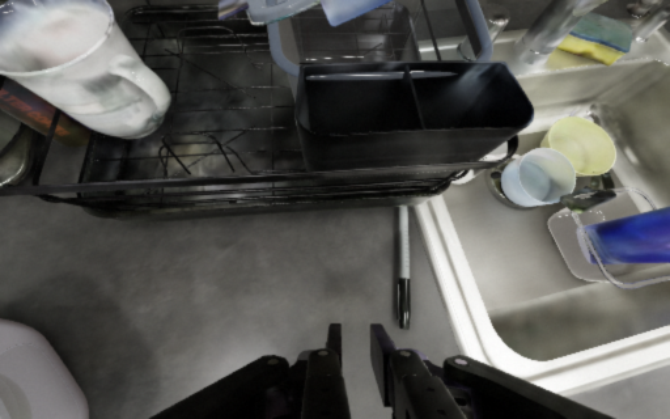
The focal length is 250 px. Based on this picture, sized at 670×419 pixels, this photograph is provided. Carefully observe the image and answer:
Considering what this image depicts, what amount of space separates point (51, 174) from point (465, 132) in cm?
43.5

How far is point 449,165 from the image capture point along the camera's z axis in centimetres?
17.6

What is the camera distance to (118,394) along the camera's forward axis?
22.6 cm

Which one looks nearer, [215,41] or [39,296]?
[39,296]

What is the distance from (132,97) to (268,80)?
168 millimetres

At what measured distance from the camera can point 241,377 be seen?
0.081 meters

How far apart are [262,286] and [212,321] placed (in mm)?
57

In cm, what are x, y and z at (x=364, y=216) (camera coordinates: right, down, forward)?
(3.5, 0.9, 29.6)

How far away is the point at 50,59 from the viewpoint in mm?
218

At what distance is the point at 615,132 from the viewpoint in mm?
499

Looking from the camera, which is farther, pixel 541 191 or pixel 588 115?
pixel 588 115

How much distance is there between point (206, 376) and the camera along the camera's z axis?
0.769ft

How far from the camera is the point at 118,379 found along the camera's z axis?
0.230 m

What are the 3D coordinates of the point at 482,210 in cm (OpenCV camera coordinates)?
(26.5, 0.1, 44.9)

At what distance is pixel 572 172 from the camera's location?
0.409 meters

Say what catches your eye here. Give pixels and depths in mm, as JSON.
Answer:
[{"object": "pale blue dish", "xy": [545, 169], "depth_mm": 455}, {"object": "black dish rack", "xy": [228, 180], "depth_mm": 168}, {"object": "cutlery holder", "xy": [411, 109], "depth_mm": 162}, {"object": "marker pen", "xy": [405, 261], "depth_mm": 269}]

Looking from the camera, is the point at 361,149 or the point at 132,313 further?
the point at 132,313

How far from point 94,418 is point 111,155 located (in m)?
0.252
